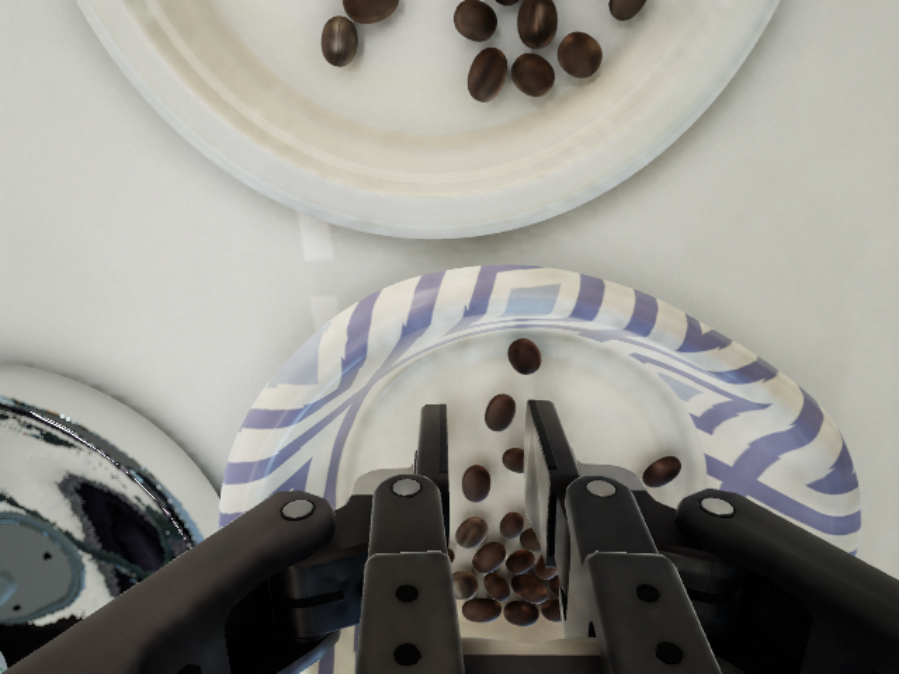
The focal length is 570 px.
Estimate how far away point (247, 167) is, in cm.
12.4
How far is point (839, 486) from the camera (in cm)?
12.6
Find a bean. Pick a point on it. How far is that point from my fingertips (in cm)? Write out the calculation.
Where the fingertips would meet: at (486, 436), depth: about 14.7 cm
Bean: at (500, 414), depth: about 15.5 cm
Forward = object depth - fingertip depth = 15.5 - 14.7 = 0.8 cm
Right of the fingertips: about 0.4 cm
Down from the fingertips: about -0.5 cm
Distance = sqrt(forward^2 + right^2 + down^2) = sqrt(0.8^2 + 0.4^2 + (-0.5)^2) = 1.0 cm
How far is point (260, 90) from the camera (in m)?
0.129
